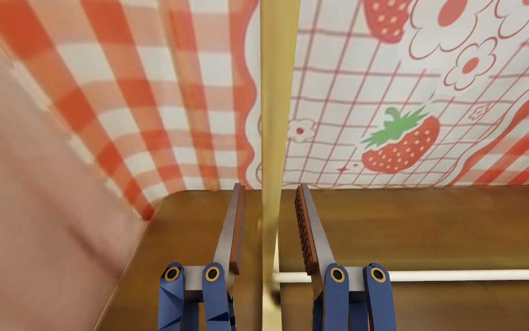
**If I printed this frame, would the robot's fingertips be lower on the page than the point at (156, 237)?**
No.

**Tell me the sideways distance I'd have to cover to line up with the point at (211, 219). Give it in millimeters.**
My estimate is 106 millimeters to the left.

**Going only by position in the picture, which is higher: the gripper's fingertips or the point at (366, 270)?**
The gripper's fingertips are higher in the picture.

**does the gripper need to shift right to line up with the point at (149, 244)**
No

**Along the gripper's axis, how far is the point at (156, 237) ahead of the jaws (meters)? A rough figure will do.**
Around 0.06 meters to go.

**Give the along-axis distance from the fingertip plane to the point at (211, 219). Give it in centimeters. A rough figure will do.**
About 10 centimeters, forward only.

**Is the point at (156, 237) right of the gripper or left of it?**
It's left for the point at (156, 237).

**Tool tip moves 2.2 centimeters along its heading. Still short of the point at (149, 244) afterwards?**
Yes

